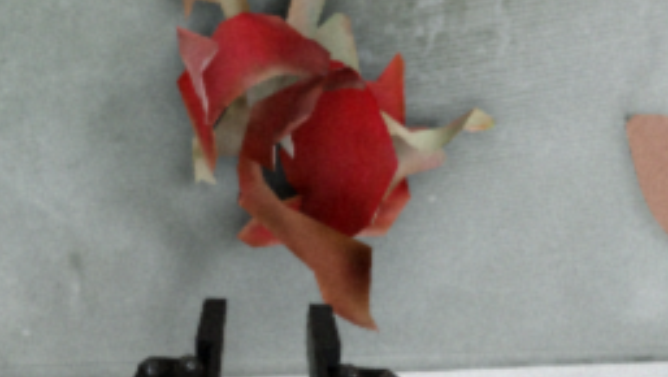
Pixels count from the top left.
Q: What depth does the camera see the dark red scrap at pixel [323, 253] at? Answer in a sentence.
A: Its depth is about 8.2 inches.
Q: Say whether the point at [435, 282] sits closer to the lens than the point at [131, 136] does. Reply YES or NO.
A: NO
Q: Report the depth value at the point at [643, 123]. Tell me briefly.
A: Depth: 9.5 inches.
Q: Which object has the greater depth, the point at [16, 357] or the point at [219, 139]? Answer in a sentence.
A: That would be the point at [16, 357].
